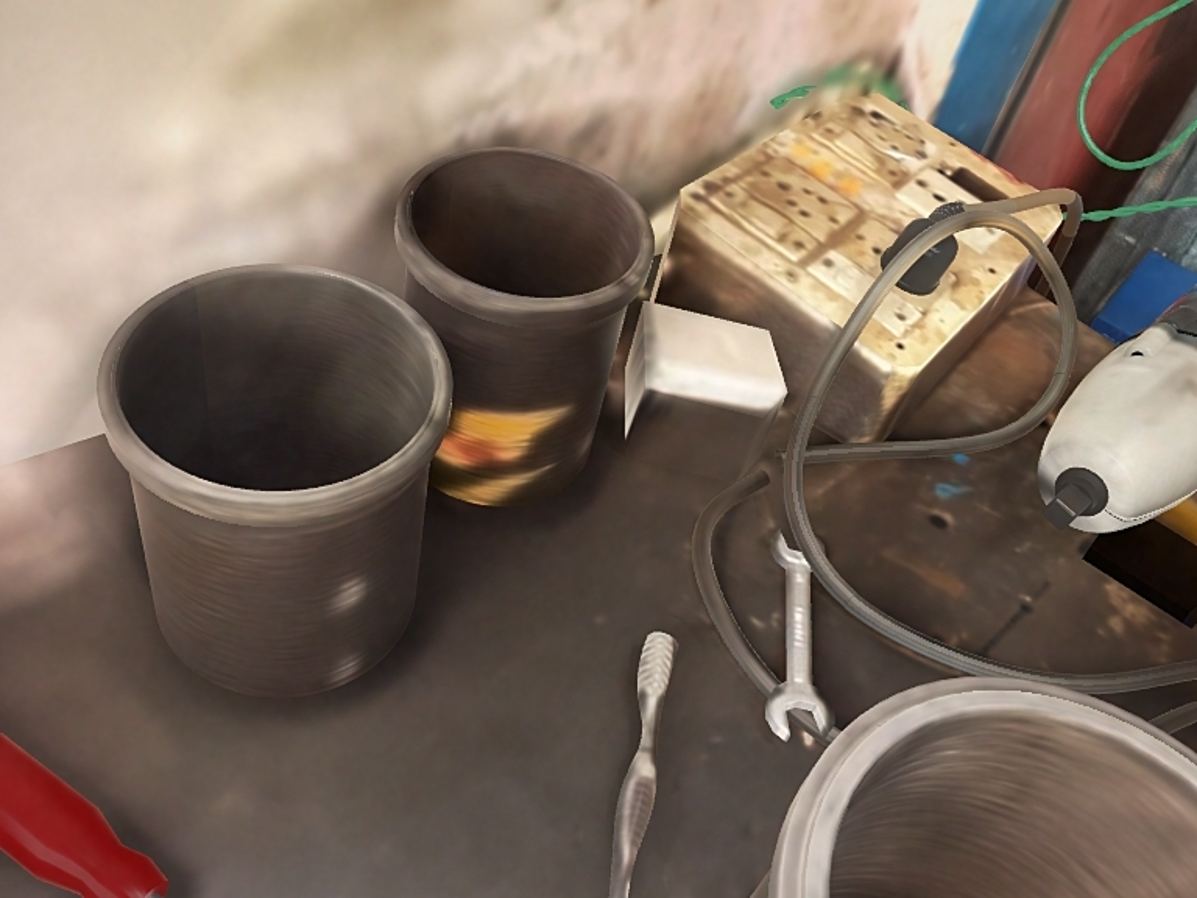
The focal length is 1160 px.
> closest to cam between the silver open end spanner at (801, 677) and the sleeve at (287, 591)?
The sleeve, I think.
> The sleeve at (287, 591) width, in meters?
About 0.103m, judging by the image.
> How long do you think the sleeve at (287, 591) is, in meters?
I'd say 0.154m.
